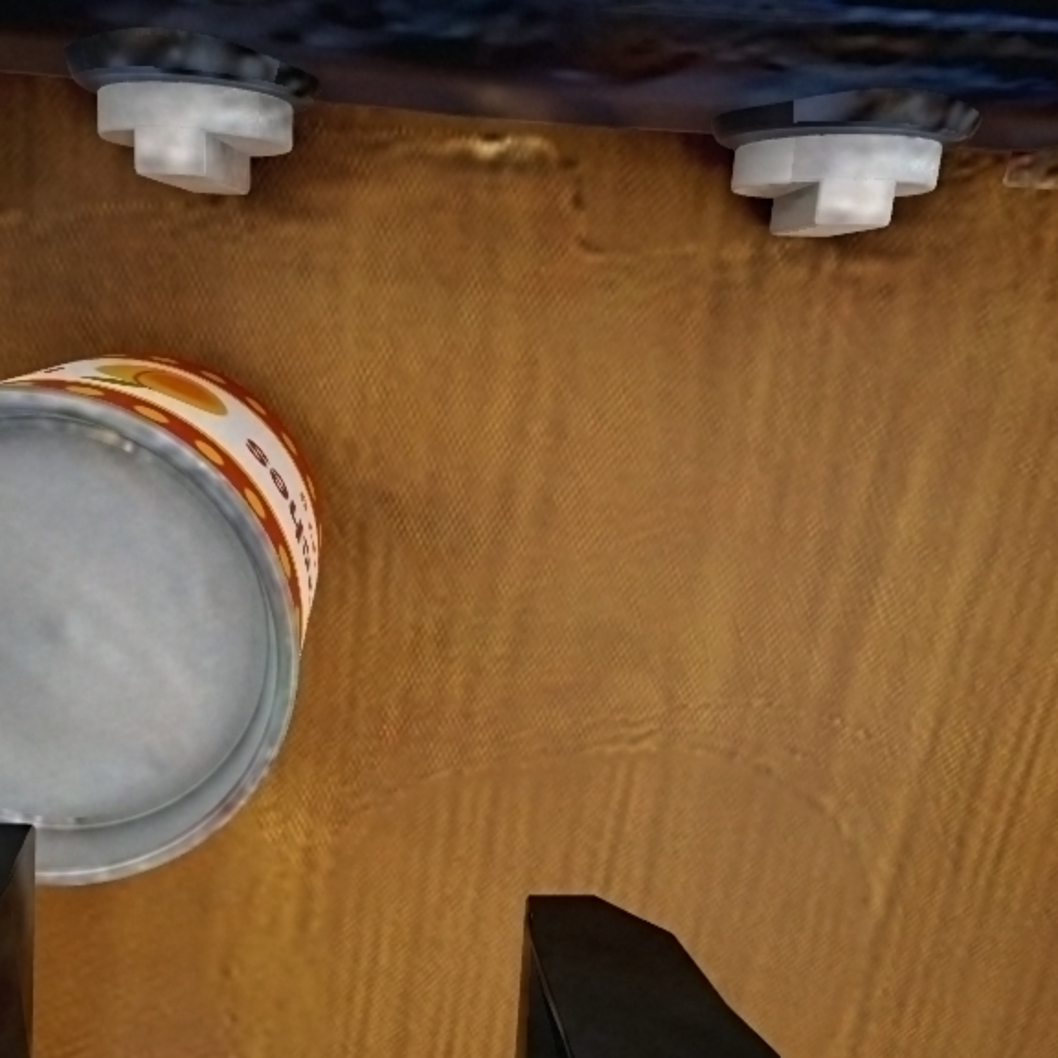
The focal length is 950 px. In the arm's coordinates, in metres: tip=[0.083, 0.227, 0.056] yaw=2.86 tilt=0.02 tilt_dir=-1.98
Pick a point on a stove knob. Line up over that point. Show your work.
Stove knob: at (201, 122)
Spot straight below the gripper: (334, 621)
Gap right in the image: about -0.014 m
Gap up in the image: about 0.082 m
Image right, in the arm's axes = (cos(yaw), sin(yaw)) = (cos(2.86), sin(2.86)) = (-0.961, 0.278)
Image up, in the arm's axes = (-sin(yaw), cos(yaw)) = (-0.278, -0.961)
Move = gap right * image right + gap up * image up = -0.014 * (-0.961, 0.278) + 0.082 * (-0.278, -0.961) = (-0.009, -0.083) m
Target = tip + move = (0.083, 0.227) + (-0.009, -0.083) = (0.074, 0.144) m
Distance to move = sqrt((-0.009)^2 + (-0.083)^2) = 0.083 m
Lined up before the move (within 0.02 m)? 0.083 >= 0.02, so no
